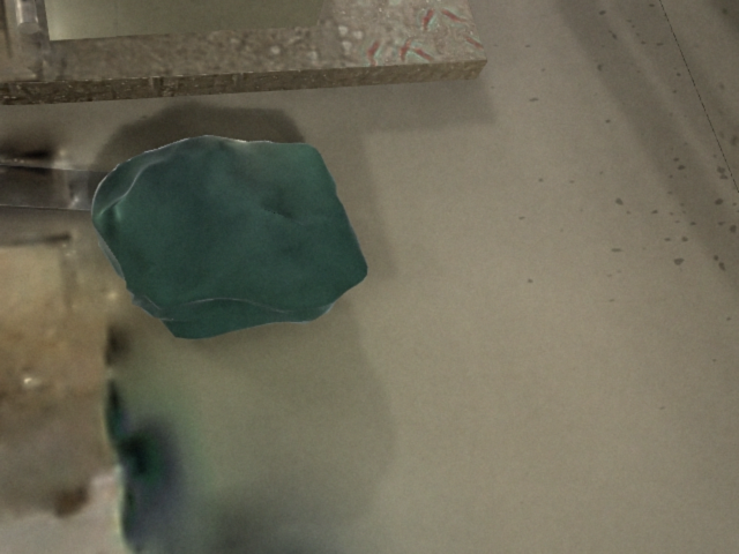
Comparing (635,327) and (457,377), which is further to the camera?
(635,327)

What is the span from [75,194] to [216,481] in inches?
7.44

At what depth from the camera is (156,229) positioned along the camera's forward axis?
0.425 meters

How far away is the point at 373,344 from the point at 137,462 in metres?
0.156

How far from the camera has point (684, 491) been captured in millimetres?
543

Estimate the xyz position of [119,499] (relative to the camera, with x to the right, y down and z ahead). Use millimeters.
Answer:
(-135, 120, 450)

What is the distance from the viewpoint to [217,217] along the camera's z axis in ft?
1.439

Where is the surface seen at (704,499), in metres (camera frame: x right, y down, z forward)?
(0.220, 0.146, 0.545)

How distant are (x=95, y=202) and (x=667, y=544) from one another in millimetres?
405

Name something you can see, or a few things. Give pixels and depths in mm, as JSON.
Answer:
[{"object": "green cloth", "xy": [209, 253], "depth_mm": 436}]

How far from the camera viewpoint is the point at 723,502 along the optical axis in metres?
0.548

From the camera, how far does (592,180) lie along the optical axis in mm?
613

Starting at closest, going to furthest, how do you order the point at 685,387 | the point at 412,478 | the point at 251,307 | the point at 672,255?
the point at 251,307 → the point at 412,478 → the point at 685,387 → the point at 672,255

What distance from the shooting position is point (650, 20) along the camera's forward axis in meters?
0.688

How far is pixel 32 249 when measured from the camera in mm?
484

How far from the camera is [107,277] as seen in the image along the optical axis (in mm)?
490

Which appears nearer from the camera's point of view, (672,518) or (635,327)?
(672,518)

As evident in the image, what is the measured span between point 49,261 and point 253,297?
131 millimetres
